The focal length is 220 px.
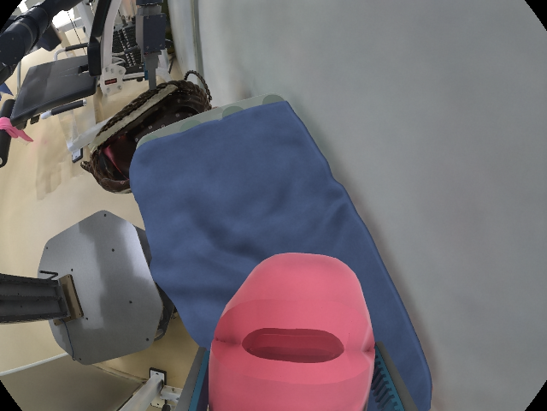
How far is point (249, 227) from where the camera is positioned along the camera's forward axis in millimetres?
232

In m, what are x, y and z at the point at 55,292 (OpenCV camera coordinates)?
(-0.804, 0.321, 0.499)

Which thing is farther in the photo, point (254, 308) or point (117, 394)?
point (117, 394)

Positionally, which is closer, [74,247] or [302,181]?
[302,181]

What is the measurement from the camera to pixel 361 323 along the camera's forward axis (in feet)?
0.251

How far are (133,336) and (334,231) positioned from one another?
756 mm

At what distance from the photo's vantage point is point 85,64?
72.7 cm

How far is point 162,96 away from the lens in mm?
452

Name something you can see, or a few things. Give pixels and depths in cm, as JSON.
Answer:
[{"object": "black padded bench", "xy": [49, 92], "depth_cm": 57.6}, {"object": "pale green bottle pack", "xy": [233, 106], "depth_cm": 28.8}]

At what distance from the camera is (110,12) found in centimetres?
53.4

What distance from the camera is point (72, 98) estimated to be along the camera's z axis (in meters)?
0.664

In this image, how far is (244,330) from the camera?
83 millimetres

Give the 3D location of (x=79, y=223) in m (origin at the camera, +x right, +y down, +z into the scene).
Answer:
(-0.762, 0.069, 0.646)

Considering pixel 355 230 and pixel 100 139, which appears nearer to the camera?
pixel 355 230

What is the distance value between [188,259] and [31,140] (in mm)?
1578

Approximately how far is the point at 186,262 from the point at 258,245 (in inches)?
3.05

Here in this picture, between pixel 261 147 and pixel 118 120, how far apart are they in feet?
1.334

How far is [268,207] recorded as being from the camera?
9.60 inches
